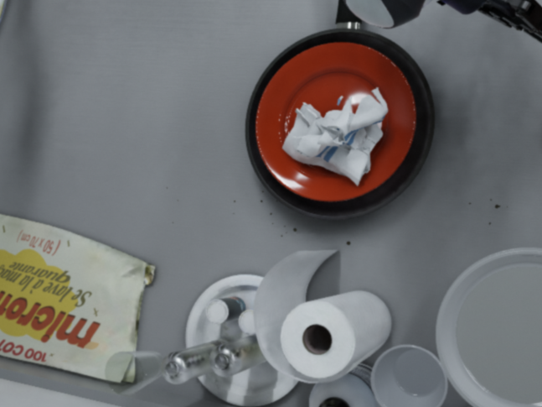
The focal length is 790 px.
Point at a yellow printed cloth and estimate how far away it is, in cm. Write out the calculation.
Pixel: (34, 320)
Endpoints: (15, 359), (47, 225)
Size in the image = √((47 − 15)² + (359 − 225)²) = 138 px
Real size ≈ 27.2 cm
Depth = focal length × real size ÷ size in the image = 790 × 27.2 ÷ 138 = 155.7 cm
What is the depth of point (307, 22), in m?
1.371
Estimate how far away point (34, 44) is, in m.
1.584
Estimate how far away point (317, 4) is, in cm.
136.5
